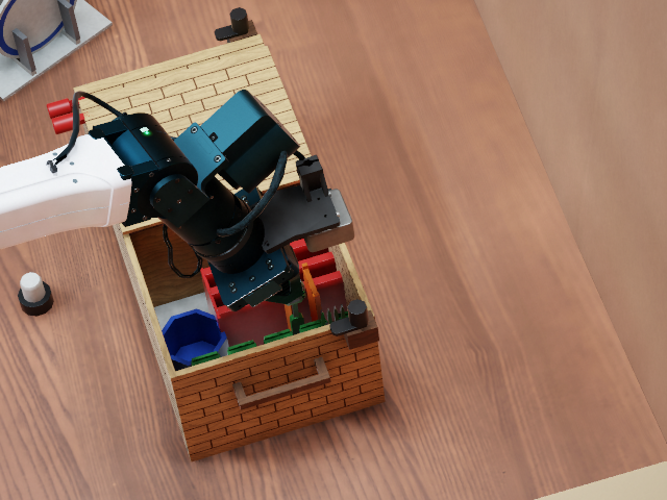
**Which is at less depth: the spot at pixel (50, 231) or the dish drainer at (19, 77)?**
The spot at pixel (50, 231).

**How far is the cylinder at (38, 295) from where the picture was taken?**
Approximately 2.29 m.

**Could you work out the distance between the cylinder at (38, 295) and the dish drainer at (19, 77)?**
Approximately 0.30 m.

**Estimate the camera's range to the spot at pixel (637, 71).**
Approximately 1.98 m.

